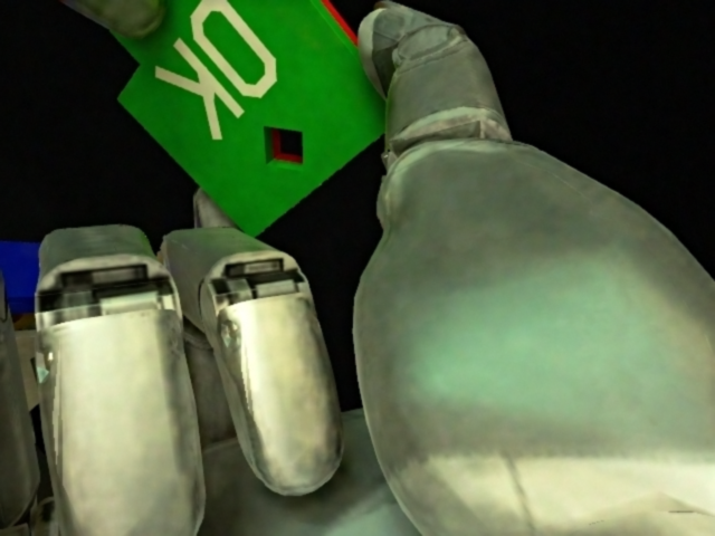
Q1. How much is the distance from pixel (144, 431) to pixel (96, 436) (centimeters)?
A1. ~0.4 cm

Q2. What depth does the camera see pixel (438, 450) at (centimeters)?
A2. ~4.4 cm

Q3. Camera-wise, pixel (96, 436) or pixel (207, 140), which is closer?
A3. pixel (96, 436)

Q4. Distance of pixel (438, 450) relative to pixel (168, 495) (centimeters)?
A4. ~2.8 cm

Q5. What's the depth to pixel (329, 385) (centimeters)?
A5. ~6.7 cm

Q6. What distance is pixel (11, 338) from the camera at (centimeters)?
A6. ~7.6 cm

